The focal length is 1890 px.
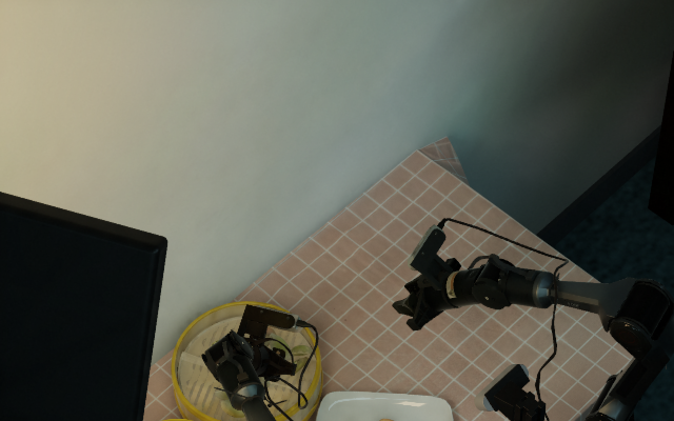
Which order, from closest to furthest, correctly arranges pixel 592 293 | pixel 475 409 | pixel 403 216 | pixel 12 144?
1. pixel 12 144
2. pixel 592 293
3. pixel 475 409
4. pixel 403 216

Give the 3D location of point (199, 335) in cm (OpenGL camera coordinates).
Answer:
(-24.0, -21.8, -330.6)

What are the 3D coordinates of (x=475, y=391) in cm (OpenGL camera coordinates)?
(23.9, -31.1, -326.4)

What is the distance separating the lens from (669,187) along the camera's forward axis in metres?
4.31

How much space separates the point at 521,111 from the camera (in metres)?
3.85

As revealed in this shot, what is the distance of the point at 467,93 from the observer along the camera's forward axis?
11.873 ft

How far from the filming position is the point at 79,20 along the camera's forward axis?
2611mm

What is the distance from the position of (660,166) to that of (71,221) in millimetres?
2717

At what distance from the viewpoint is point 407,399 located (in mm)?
3240

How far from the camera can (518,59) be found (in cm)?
370.1

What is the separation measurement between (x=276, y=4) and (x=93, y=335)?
125.6 centimetres

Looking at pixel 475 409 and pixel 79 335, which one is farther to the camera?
pixel 475 409

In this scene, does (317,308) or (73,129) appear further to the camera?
(317,308)

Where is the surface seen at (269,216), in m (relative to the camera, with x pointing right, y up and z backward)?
(-0.119, -0.010, -3.321)

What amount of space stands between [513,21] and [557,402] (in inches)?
30.37

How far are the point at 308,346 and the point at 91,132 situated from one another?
674 millimetres

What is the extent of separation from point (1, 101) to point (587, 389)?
47.42 inches

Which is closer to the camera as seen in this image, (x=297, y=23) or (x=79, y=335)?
(x=79, y=335)

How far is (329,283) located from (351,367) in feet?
0.61

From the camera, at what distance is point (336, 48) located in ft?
10.38

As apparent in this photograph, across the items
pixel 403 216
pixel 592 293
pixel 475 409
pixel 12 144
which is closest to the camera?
pixel 12 144

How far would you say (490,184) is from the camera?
394.1cm

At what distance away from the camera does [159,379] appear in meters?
3.30
